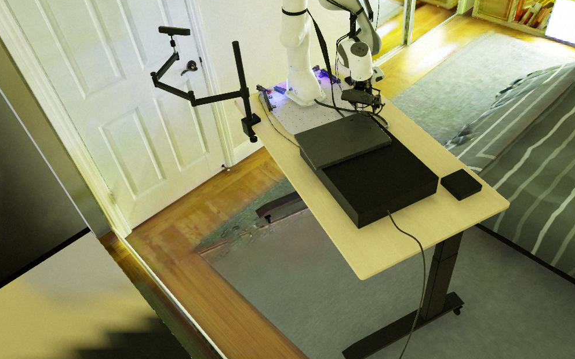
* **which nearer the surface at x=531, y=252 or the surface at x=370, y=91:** the surface at x=370, y=91
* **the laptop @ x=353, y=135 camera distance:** 6.2 ft
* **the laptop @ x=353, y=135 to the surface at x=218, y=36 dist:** 4.1 ft
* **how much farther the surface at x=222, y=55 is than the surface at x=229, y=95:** 2.4 ft
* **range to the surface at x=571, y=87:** 9.7 ft
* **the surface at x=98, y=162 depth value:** 8.3 ft
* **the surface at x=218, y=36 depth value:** 8.8 ft
